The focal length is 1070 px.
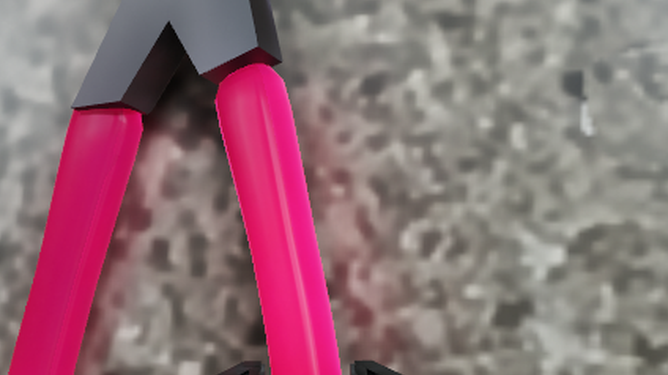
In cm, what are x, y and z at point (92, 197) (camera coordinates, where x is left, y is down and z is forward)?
(3.9, 0.2, 17.4)

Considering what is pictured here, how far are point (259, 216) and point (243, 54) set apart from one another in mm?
25

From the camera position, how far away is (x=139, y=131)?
0.580ft

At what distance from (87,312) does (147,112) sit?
1.37 inches

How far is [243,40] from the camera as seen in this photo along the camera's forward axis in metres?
0.162

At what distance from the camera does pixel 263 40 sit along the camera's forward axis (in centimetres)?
16.3

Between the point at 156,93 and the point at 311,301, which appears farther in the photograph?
the point at 156,93

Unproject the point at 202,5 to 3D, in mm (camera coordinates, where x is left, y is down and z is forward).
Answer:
(20, -28, 166)

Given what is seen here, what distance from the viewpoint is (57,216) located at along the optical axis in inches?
6.92

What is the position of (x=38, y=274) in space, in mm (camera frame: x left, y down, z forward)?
(49, 14, 176)

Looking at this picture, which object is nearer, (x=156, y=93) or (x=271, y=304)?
(x=271, y=304)

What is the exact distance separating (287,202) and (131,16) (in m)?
0.043

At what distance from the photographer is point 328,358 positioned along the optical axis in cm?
15.1

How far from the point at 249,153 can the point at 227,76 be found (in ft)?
0.049

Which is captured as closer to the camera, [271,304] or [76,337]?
[271,304]

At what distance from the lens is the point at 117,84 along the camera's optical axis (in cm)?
17.2

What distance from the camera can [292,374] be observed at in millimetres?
150

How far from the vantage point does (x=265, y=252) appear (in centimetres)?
15.5

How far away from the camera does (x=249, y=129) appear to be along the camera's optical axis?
6.32 inches
